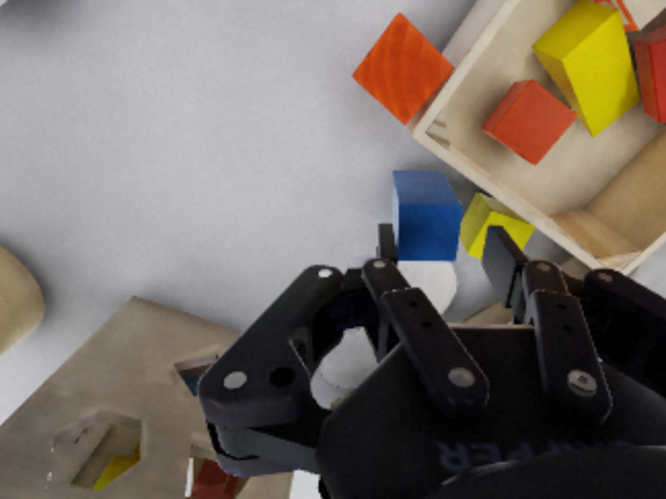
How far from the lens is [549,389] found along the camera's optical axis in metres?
0.07

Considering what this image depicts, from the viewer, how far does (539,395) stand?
7.5 cm

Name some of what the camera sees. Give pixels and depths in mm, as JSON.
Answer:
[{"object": "blue block", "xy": [424, 237], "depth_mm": 170}, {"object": "yellow wedge", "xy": [597, 37], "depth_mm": 153}]

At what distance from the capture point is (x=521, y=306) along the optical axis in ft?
0.41

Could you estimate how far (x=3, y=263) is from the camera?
0.860 ft

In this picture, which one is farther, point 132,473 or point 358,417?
point 132,473

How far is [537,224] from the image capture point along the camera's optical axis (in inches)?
6.26

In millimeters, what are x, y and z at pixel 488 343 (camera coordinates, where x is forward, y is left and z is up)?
(90, -41, -25)

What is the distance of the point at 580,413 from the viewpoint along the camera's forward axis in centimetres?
6.5

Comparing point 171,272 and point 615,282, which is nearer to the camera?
point 615,282

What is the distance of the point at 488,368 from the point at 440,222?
94 mm

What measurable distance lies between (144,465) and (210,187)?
150 millimetres

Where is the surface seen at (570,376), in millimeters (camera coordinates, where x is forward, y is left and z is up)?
(70, -50, -27)

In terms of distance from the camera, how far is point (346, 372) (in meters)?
0.29

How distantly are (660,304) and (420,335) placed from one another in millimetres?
76

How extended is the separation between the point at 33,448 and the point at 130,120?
168 mm

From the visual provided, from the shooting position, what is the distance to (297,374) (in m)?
0.08

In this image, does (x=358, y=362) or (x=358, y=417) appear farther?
(x=358, y=362)
